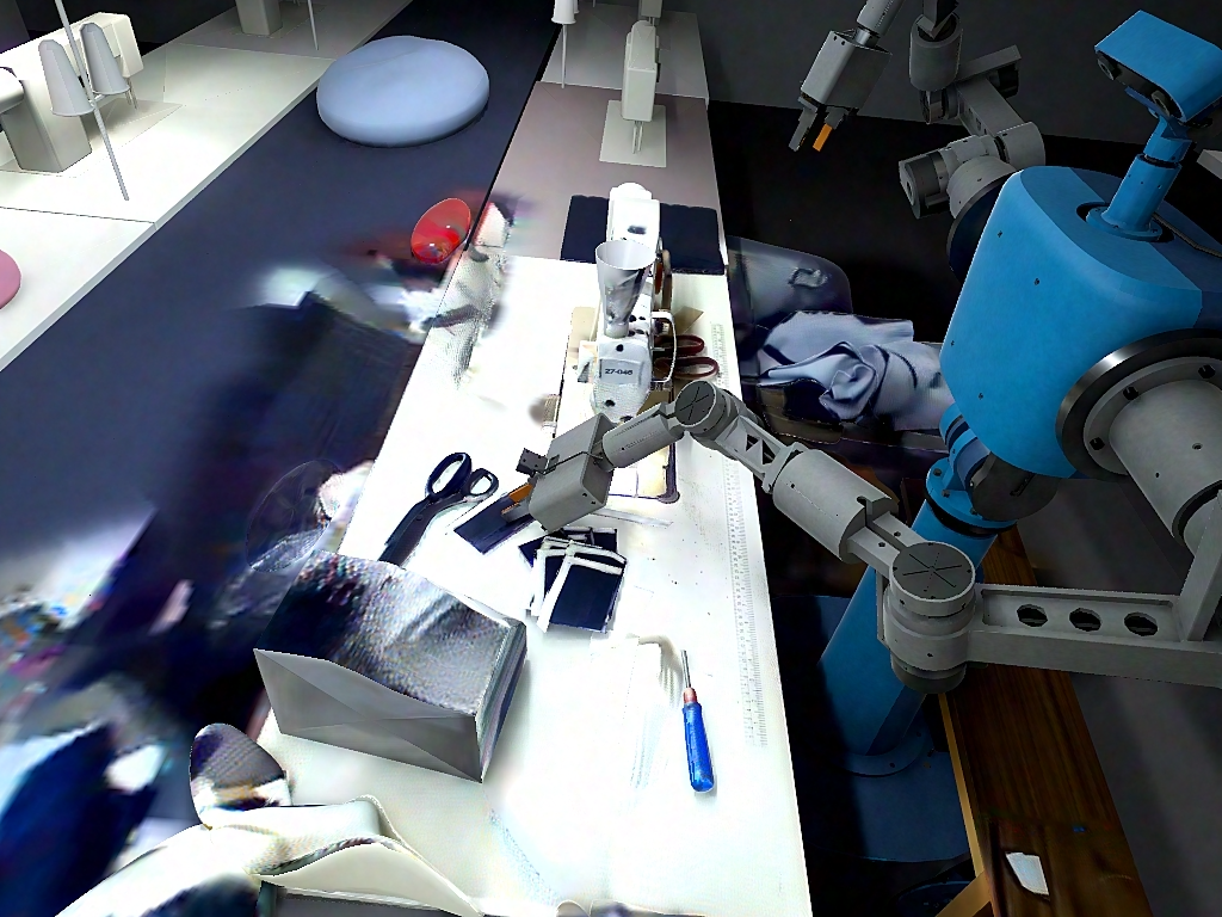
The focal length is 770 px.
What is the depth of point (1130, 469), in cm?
67.2
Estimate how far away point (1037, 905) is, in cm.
97.2
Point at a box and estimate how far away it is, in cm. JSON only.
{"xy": [352, 654], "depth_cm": 66.8}
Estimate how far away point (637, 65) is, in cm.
186.3
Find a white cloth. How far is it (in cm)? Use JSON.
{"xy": [372, 850], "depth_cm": 61.6}
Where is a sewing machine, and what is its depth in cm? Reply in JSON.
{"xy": [628, 307], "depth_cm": 90.7}
